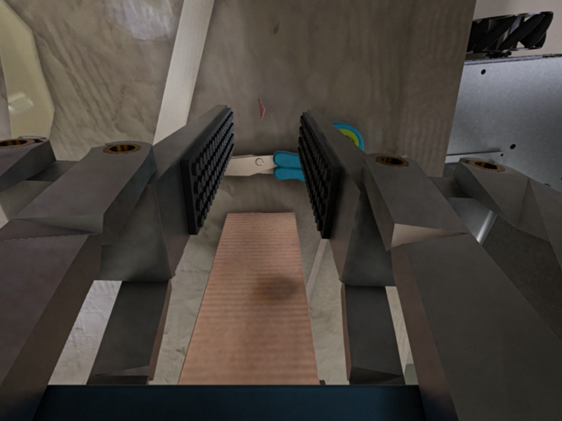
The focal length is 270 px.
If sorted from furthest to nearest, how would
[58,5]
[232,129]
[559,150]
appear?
[559,150] → [58,5] → [232,129]

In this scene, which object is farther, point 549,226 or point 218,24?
point 218,24

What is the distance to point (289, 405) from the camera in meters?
0.02

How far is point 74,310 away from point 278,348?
0.11m

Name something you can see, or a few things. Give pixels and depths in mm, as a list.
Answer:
- narrow strip (313, 273): 252 mm
- cream strip (40, 109): 178 mm
- long white strip (190, 53): 163 mm

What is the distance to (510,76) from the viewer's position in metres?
0.57

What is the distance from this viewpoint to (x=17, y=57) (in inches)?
6.43

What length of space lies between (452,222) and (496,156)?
79.1cm

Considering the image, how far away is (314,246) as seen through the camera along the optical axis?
24.0 cm

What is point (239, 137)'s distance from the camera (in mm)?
192

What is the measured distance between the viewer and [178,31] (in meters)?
0.16

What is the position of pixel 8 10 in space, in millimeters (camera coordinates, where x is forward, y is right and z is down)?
(152, -151, -111)

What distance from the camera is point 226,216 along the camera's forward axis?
0.21 meters

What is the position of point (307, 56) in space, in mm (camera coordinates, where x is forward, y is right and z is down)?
(169, 16, -95)

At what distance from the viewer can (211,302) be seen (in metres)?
0.14

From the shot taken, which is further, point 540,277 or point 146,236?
point 540,277

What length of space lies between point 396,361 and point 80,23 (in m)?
0.22

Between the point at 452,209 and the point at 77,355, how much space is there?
0.40 metres
